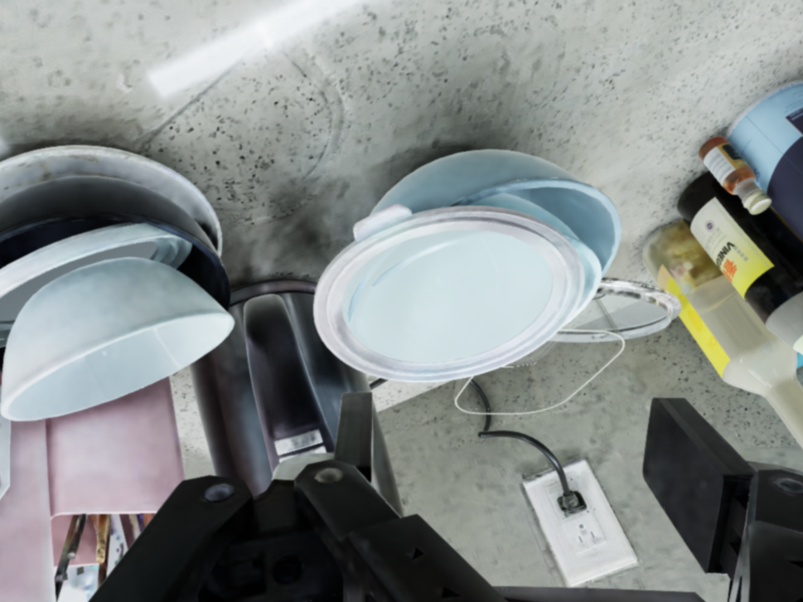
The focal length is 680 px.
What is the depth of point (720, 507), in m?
0.125
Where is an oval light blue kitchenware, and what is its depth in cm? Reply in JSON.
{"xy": [488, 284], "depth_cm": 47.1}
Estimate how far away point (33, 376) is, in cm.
36.8
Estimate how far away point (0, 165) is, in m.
0.384
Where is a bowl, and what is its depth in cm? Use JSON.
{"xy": [86, 361], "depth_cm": 48.6}
